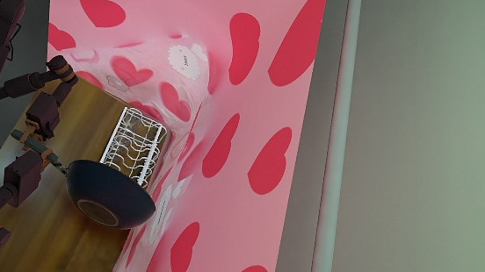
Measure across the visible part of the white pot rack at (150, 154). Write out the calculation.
Real size: about 21.0 cm
Edge pixels: (111, 135), (158, 156)
Size in the image = sqrt((158 - 111)^2 + (156 - 135)^2) = 51 px
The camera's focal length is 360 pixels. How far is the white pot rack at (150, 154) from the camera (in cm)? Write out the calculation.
Distance from the camera = focal length * real size / size in the image = 360 * 21.0 / 51 = 148.2 cm
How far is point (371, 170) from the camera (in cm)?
82.4
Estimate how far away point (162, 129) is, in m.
1.553
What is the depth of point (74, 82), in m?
1.209
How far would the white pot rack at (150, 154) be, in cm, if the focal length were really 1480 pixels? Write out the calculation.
Distance from the camera = focal length * real size / size in the image = 1480 * 21.0 / 51 = 609.4 cm
